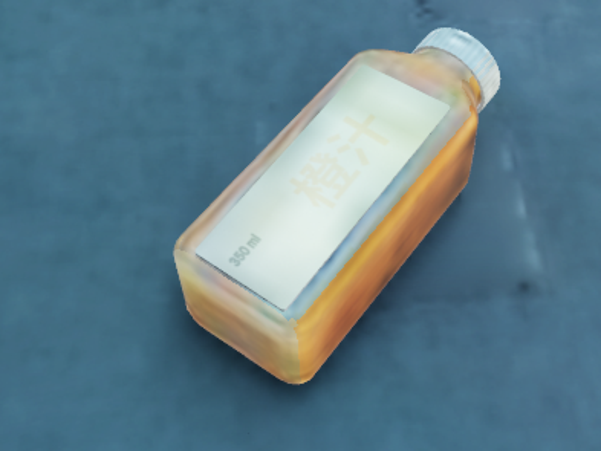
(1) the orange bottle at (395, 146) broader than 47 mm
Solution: yep
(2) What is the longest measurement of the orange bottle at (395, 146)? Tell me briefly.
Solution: 148 mm or so.
